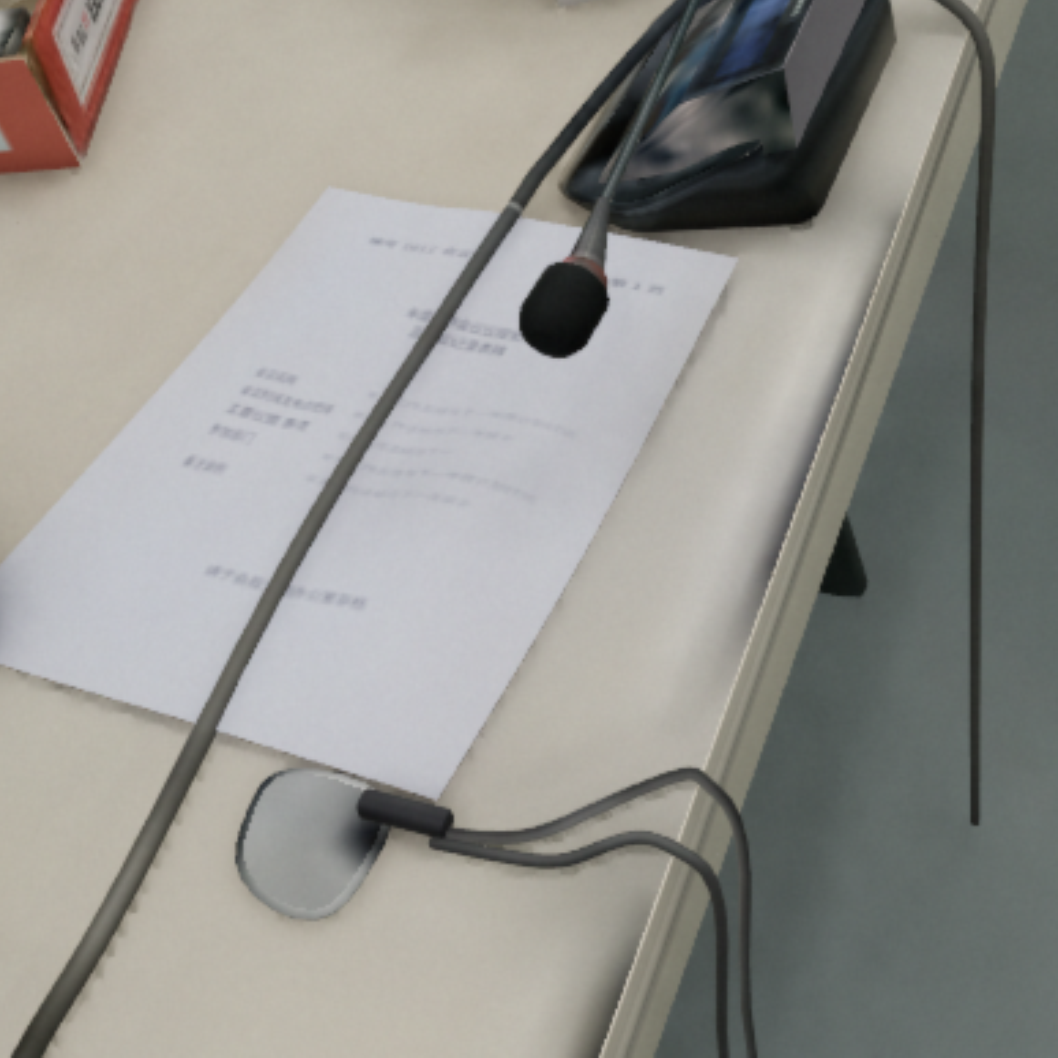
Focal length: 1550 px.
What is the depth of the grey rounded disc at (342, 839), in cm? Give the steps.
True size ≈ 5.1 cm
Opposite edges: (316, 921), (361, 781)
Size in the image = √((361 - 316)² + (921 - 781)²) = 147 px
Distance = focal length × true size / size in the image = 1550 × 5.1 / 147 = 53.8 cm
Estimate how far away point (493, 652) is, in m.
0.563
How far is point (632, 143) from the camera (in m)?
0.632
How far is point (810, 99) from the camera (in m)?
0.727
